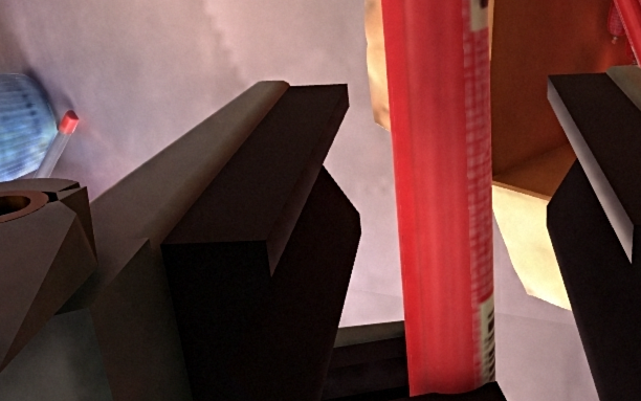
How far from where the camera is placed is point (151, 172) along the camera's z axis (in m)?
0.070

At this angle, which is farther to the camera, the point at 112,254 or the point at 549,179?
the point at 549,179

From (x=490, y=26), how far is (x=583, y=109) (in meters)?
0.376

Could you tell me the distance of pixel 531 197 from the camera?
0.449m

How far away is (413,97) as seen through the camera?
12.4 cm

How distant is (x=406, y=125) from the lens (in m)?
0.127

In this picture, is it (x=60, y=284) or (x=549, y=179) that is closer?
(x=60, y=284)

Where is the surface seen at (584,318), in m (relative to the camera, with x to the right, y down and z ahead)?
(0.027, 0.012, 0.074)

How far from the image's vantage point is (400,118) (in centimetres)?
12.7

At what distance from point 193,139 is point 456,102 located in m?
0.057

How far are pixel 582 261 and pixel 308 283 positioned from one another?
30mm

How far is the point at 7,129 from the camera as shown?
145.5 centimetres

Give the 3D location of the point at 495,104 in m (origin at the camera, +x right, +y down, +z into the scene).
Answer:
(0.108, -0.059, 0.461)

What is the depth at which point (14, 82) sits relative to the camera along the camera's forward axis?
59.10 inches

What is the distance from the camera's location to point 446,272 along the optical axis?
13.3cm

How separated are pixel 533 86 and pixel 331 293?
430 millimetres
